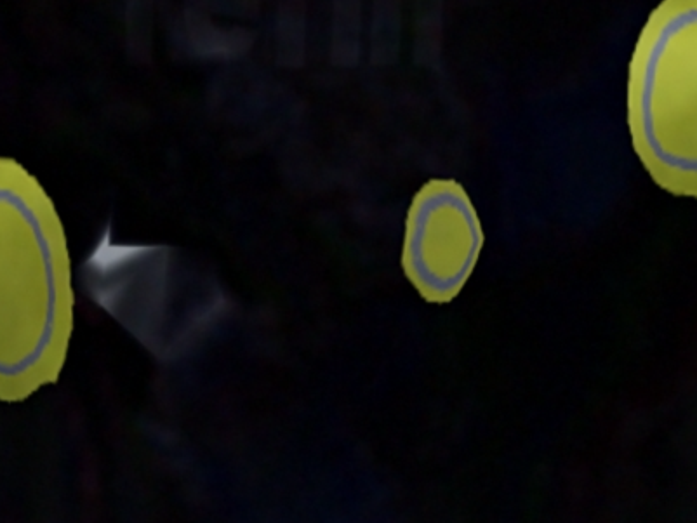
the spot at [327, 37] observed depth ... 0.450 m
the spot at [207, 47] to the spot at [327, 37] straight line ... 0.011 m
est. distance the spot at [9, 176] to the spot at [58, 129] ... 0.006 m
